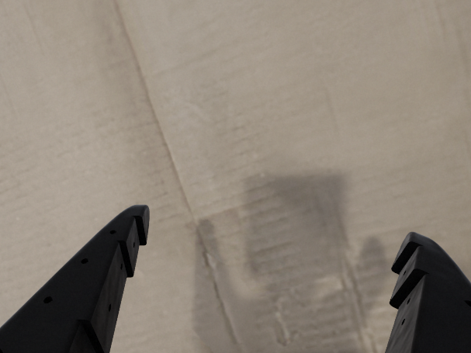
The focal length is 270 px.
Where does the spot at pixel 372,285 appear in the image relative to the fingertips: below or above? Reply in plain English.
The spot at pixel 372,285 appears below the fingertips in the image.
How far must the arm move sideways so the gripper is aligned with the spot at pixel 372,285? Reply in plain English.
The lateral move that lines the hand up with the spot at pixel 372,285 is 0.081 m to the right.
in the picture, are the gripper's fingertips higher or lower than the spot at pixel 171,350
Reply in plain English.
In the picture, the gripper's fingertips appear higher than the spot at pixel 171,350.
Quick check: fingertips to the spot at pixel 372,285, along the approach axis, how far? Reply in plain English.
Depth-wise, along the approach, the spot at pixel 372,285 lies in front of the fingers by 0.010 m.
